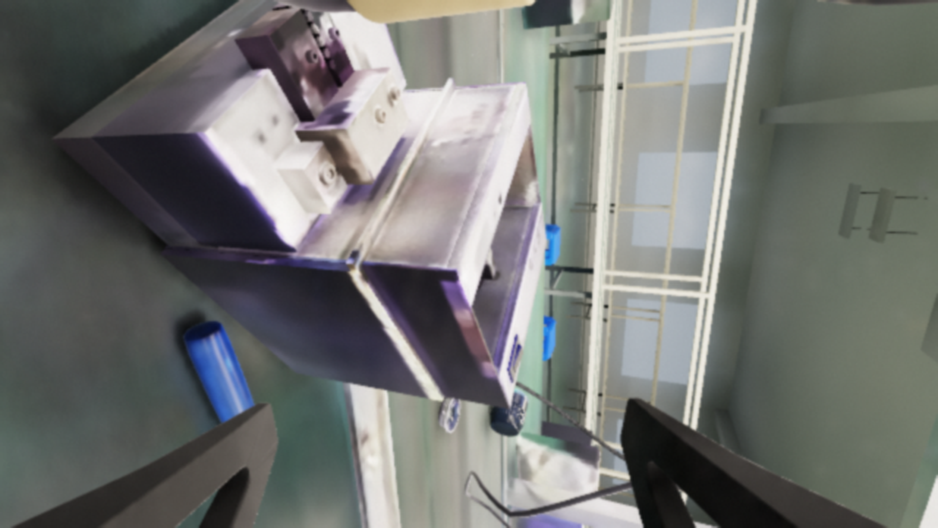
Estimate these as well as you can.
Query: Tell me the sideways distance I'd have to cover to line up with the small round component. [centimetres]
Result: left 1.5 cm
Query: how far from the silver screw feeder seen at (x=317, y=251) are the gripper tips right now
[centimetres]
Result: around 9.2 cm
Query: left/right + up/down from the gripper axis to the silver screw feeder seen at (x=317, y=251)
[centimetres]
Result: left 5.3 cm / up 1.8 cm
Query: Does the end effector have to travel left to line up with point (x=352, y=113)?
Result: yep
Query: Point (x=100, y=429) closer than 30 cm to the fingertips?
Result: yep
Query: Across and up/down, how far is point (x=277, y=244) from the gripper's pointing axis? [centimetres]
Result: left 6.7 cm / up 2.2 cm
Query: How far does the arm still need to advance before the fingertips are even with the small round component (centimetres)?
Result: around 32.5 cm
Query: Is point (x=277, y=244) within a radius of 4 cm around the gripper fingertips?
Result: nope
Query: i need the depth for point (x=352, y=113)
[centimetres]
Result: around 15.9 cm
